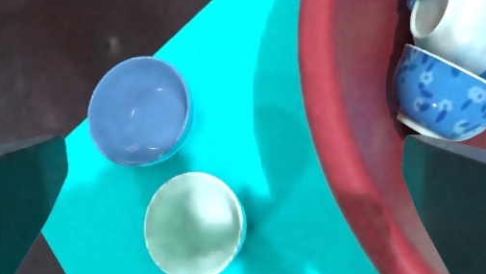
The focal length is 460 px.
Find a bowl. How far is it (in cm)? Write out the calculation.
Location: (205, 242)
Endpoints: (156, 264), (230, 189)
Span in the image = sqrt((230 - 156)**2 + (264 - 189)**2) = 105 px
Actual span ~ 8.1 cm
Distance = focal length * actual span / span in the image = 460 * 8.1 / 105 = 35.5 cm
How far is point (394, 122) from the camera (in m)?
0.347
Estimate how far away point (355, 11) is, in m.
0.290
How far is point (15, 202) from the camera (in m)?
0.094
